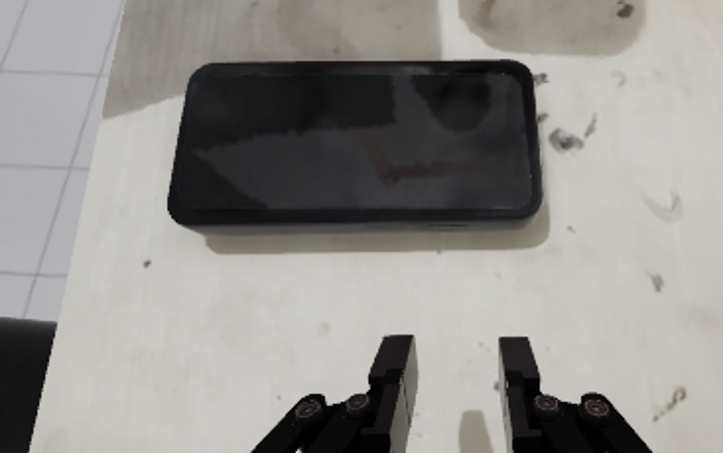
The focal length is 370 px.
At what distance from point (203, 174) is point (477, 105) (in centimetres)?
12.5

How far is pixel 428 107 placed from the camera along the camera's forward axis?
0.174 m

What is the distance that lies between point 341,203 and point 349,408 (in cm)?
10.6

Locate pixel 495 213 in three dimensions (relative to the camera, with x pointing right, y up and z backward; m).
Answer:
(0.059, 0.006, -0.147)

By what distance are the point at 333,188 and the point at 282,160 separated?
27 mm

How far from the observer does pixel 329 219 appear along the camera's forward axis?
0.553 ft

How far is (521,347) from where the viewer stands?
3.31 inches

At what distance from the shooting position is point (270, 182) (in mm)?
182

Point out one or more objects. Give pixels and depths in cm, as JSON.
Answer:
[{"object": "black smartphone", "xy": [406, 119], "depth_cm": 17.4}]

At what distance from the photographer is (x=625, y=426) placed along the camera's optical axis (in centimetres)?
5.5

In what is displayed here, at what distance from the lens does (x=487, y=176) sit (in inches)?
6.05

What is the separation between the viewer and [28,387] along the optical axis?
330 millimetres

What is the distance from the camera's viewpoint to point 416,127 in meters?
0.172

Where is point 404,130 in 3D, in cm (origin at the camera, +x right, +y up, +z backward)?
(2.5, 4.2, -17.3)
